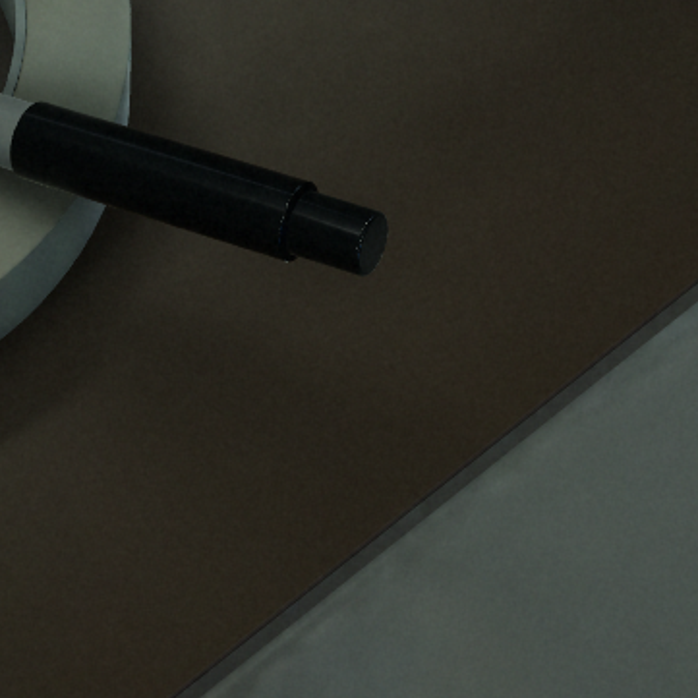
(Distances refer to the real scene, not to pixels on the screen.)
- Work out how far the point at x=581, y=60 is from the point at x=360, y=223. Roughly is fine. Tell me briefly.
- Looks like 9 centimeters.
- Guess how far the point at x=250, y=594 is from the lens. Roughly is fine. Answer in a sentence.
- I'd estimate 40 centimeters.
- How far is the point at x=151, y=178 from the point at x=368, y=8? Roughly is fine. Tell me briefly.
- Approximately 8 centimeters.
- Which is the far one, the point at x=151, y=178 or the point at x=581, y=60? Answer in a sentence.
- The point at x=581, y=60 is further away.
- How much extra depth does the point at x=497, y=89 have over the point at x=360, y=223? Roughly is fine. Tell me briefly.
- Roughly 7 centimeters.
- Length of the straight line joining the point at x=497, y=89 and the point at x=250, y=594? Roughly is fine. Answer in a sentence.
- My estimate is 10 centimeters.
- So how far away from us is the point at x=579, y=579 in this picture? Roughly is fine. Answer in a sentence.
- I'd say 128 centimeters.
